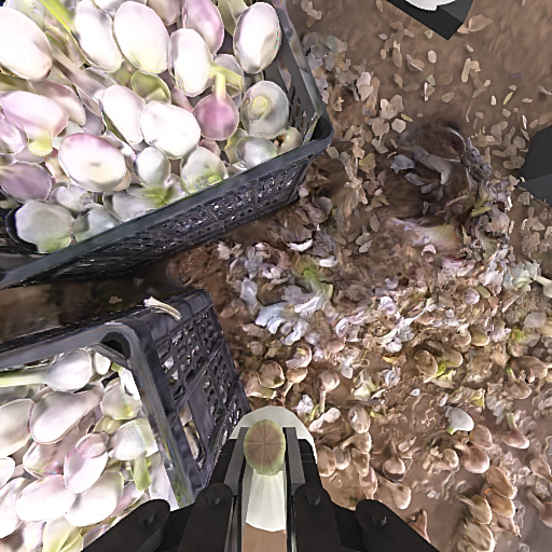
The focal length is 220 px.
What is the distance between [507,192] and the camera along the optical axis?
0.402 meters

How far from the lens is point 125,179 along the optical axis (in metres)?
0.278

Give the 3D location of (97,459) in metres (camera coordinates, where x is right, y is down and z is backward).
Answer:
(-0.178, 0.183, -0.217)

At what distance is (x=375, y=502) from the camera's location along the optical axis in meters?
0.069

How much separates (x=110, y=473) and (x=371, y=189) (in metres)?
0.627

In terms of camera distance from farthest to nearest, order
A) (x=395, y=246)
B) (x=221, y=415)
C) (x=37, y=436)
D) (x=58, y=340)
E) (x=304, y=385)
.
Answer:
(x=304, y=385), (x=395, y=246), (x=221, y=415), (x=37, y=436), (x=58, y=340)

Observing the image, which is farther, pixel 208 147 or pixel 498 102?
pixel 498 102

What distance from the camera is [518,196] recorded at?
53.9 cm

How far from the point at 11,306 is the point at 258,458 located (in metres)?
0.652

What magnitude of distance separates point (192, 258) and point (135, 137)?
0.818ft

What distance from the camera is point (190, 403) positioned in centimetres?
25.0

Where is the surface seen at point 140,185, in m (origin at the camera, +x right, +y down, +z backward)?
(-0.183, -0.122, -0.296)

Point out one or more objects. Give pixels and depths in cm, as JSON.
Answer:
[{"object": "black plastic crate", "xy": [142, 333], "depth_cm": 19.9}, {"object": "white garlic bulb", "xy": [185, 45], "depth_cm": 23.0}]

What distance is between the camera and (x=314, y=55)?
1.332 ft

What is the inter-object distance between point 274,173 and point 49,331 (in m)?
0.523

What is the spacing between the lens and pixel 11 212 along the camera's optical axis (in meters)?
0.266

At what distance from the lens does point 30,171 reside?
26.6cm

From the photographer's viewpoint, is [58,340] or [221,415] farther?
[221,415]
